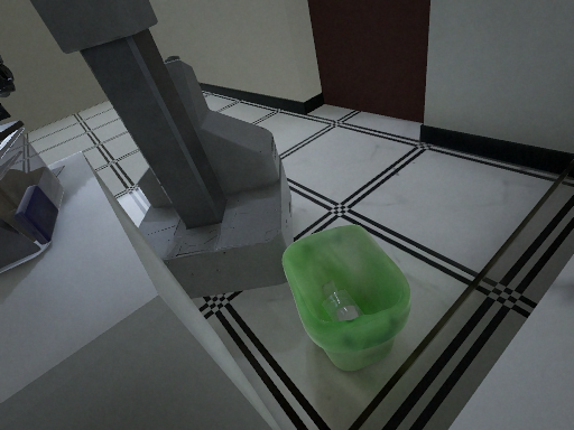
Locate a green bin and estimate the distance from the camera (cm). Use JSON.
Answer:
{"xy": [357, 265], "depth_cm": 86.0}

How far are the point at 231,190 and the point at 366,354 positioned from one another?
2.133 feet

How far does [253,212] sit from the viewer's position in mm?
934

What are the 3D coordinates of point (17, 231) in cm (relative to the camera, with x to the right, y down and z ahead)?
(-25.4, 1.5, 28.4)

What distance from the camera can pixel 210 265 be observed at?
87.5cm

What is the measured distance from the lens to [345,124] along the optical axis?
182.5 cm

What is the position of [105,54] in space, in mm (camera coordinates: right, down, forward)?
(-381, -338, 634)

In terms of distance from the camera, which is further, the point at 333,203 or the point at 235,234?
the point at 333,203

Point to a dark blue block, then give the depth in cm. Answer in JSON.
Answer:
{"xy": [46, 215], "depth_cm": 32.8}

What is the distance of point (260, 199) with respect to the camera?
3.209 feet

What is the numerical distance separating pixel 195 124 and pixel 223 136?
9.1cm

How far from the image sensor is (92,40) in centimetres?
60.3

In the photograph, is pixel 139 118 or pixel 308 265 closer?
pixel 139 118

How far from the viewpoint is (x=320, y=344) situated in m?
0.625

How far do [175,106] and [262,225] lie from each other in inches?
15.27

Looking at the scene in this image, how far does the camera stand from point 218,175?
1.000 metres

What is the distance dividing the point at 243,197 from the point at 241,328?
0.416 meters

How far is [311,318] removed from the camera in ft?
2.008

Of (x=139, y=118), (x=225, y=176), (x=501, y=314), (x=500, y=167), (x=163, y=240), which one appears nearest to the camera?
(x=139, y=118)
